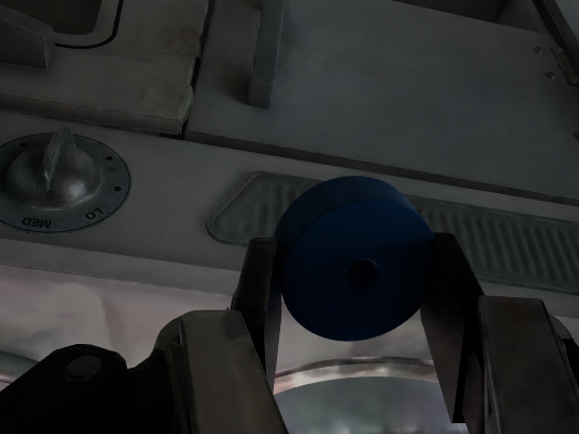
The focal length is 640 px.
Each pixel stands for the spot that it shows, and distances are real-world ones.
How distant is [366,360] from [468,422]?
6.11 inches

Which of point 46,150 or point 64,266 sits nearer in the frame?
point 64,266

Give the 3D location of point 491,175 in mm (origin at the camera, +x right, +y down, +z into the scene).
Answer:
(103, -21, 321)

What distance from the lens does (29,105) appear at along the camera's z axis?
28.8 cm

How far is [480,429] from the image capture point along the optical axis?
10.2 centimetres

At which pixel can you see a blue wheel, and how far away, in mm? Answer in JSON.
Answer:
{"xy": [329, 238], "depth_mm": 129}

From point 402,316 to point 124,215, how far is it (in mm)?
149

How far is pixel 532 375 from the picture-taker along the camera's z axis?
3.04 inches

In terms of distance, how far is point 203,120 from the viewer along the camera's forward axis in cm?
30.4

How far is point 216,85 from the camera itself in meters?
0.33

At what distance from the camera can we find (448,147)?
0.33 meters

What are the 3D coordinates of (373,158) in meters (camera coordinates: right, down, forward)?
(0.041, -0.028, 0.310)

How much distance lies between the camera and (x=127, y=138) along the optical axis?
0.29 metres

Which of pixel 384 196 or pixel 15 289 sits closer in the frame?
pixel 384 196

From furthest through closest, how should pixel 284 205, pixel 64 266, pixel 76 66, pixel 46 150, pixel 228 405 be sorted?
1. pixel 76 66
2. pixel 284 205
3. pixel 46 150
4. pixel 64 266
5. pixel 228 405

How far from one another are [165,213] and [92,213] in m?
0.03

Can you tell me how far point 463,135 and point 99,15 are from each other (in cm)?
20.5

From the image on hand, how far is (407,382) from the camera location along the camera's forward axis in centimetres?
37.7
